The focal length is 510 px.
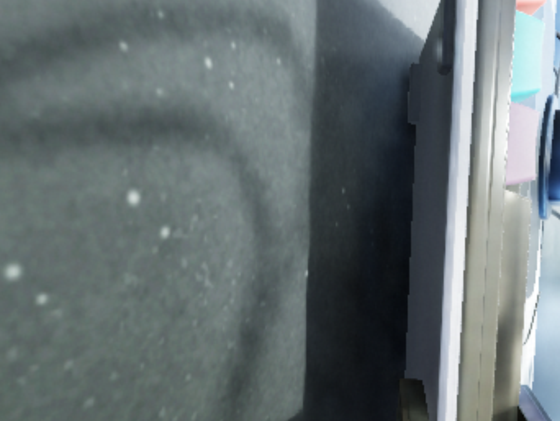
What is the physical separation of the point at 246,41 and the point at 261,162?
0.096ft

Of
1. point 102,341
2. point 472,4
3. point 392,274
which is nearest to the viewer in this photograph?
point 102,341

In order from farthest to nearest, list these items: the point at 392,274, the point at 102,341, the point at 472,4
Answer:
the point at 392,274 > the point at 472,4 > the point at 102,341

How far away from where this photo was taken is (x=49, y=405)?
0.298 feet

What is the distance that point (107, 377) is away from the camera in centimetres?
9.9

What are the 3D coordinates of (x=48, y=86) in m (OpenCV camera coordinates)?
(-0.035, -0.019, 0.089)

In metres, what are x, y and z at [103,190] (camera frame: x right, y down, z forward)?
(-0.030, -0.003, 0.098)

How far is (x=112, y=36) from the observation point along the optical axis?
0.323 ft

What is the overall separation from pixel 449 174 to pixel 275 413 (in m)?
0.082

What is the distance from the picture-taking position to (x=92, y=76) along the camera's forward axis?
0.095 m

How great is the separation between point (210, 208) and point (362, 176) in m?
0.077

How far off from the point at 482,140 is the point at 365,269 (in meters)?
0.077

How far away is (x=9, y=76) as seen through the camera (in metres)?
0.085

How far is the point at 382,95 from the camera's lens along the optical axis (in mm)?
192

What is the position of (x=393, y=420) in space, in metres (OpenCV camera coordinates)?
(0.050, 0.093, 0.216)

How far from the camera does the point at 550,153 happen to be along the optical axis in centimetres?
49.6

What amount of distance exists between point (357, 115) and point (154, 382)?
0.359 feet

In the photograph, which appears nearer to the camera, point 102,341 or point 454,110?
point 102,341

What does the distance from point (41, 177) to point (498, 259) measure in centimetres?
10.1

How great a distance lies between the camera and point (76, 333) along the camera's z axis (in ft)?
0.309

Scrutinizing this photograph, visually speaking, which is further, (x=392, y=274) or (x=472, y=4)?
(x=392, y=274)

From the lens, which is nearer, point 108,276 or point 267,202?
point 108,276

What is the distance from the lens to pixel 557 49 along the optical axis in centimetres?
65.5
